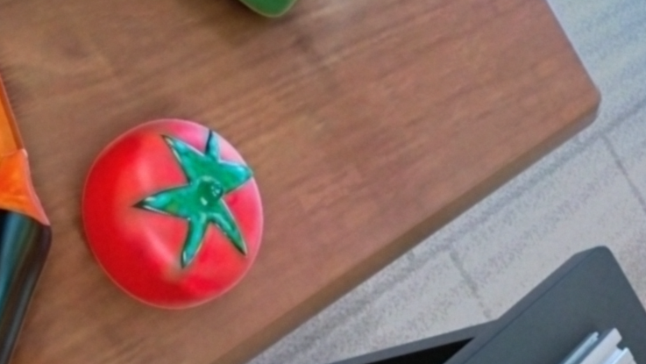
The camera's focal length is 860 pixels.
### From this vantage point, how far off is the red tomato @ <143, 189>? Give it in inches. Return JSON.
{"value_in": 9.8}

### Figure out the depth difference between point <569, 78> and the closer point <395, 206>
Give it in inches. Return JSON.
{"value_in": 3.5}

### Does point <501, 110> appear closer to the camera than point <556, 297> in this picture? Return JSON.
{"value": true}

